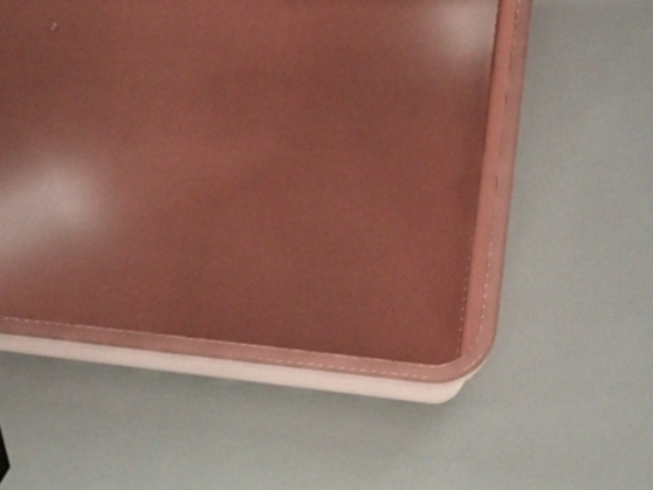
Must the jaws be moved left so they line up with the surface at (14, 305)? Return a boolean. true
Compute the distance between the fingertips and the surface at (467, 39). I need it in centimeters. Write numbers in words. twenty-two centimetres
Check the distance from my fingertips to the surface at (76, 136). I need it in centimeters. Write numbers in words. twenty-three centimetres
what's the forward distance to the surface at (14, 305) from the fingertips along the gripper's pointing direction
I need it in centimeters. Write numbers in words. sixteen centimetres
